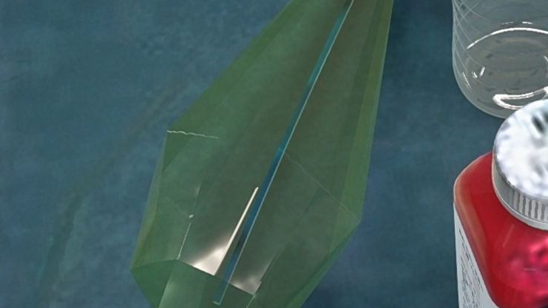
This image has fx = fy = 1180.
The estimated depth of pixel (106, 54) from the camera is 65.3 centimetres.
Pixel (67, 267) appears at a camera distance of 58.8 centimetres.
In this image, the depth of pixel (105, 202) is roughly 60.4 centimetres.
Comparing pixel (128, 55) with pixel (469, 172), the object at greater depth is pixel (128, 55).
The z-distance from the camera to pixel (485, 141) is 58.6 centimetres.
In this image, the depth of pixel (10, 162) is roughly 62.6 centimetres.
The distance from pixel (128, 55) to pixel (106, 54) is 1.2 centimetres.
